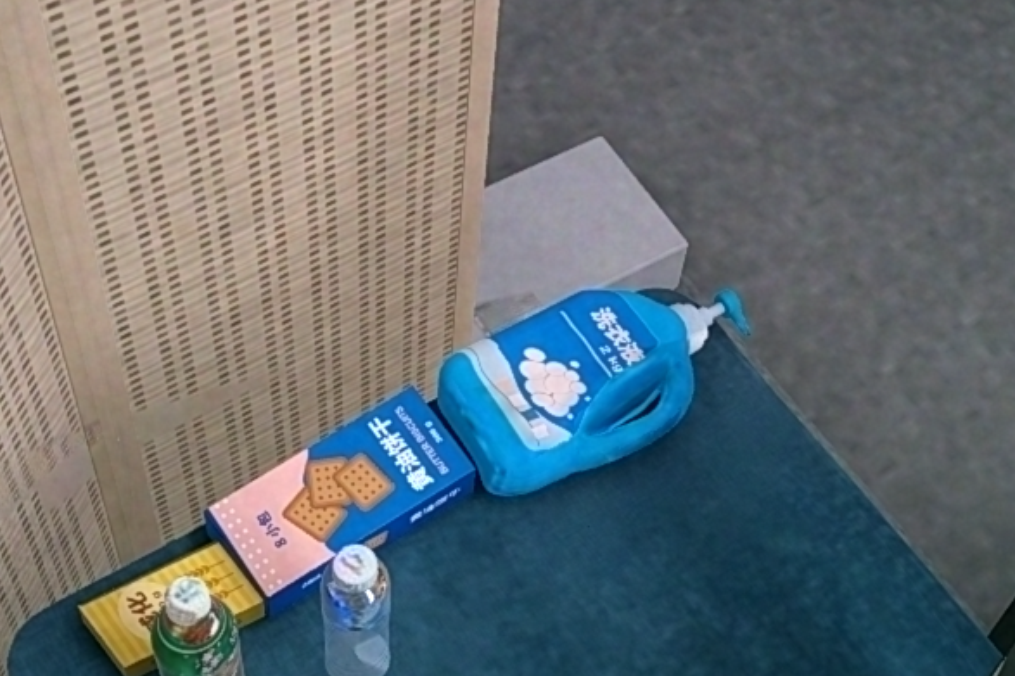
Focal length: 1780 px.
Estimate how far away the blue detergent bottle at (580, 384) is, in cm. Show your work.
Actual span ≈ 22.3 cm
Edge pixels: (463, 443), (687, 331)
Span in pixels = √((687 − 463)² + (443 − 331)²) = 250 px
Distance = focal length × actual span / span in pixels = 1780 × 22.3 / 250 = 158.8 cm
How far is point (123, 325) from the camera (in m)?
1.79
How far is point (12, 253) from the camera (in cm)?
155.0
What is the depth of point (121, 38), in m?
1.48
